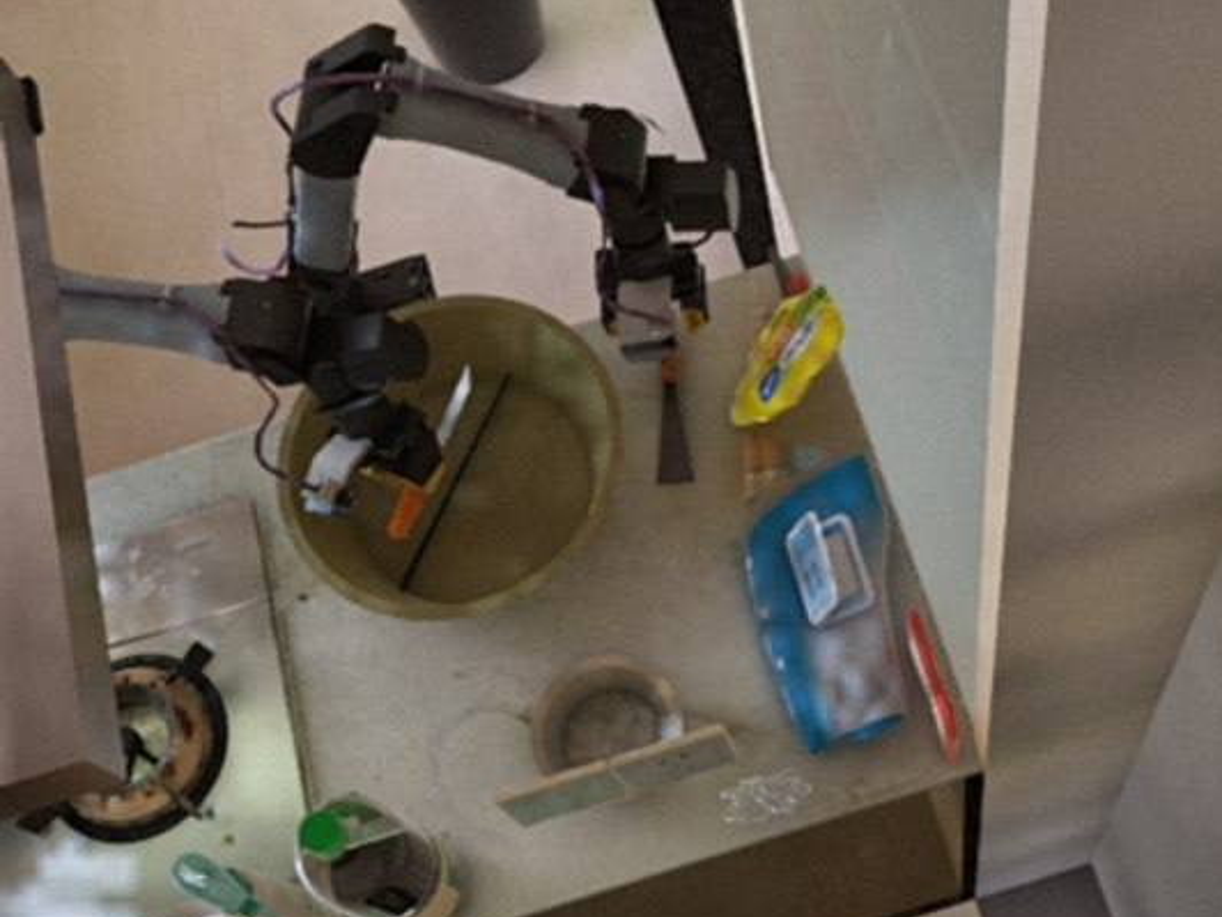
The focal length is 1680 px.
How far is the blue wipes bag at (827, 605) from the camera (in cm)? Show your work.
Physical size ≈ 12.7 cm
Endpoints: (760, 625), (883, 590)
Apparent size = sqrt((883 - 760)^2 + (625 - 590)^2) = 128 px
Depth = focal length * physical size / apparent size = 1680 * 12.7 / 128 = 166.7 cm
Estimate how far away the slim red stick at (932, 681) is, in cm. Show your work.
Physical size ≈ 14.0 cm
Endpoints: (909, 611), (957, 755)
Apparent size = sqrt((957 - 909)^2 + (755 - 611)^2) = 152 px
Depth = focal length * physical size / apparent size = 1680 * 14.0 / 152 = 154.7 cm
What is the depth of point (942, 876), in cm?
219.7
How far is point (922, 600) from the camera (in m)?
1.65
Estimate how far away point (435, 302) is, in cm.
172.2
